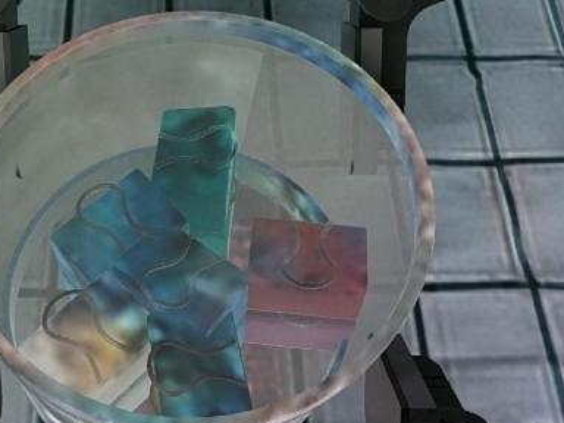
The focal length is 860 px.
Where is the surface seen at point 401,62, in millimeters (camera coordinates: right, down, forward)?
(29, -37, 215)

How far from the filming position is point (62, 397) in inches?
6.16

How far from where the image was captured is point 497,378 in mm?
268

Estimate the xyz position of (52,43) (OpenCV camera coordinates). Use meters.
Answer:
(-0.086, -0.063, 0.315)

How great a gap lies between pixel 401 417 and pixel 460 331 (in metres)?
0.12

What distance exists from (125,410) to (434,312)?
14.3 centimetres

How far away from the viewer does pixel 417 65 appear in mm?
329

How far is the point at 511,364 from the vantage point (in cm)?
27.1

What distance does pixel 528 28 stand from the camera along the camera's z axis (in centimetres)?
34.5

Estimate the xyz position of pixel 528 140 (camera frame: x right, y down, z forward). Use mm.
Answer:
(88, -26, 316)

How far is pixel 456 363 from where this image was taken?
270 mm

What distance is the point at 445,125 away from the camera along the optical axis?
31.5 centimetres

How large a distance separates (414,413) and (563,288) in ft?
0.47

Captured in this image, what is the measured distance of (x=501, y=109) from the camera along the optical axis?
0.32 m

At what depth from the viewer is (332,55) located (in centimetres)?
20.0
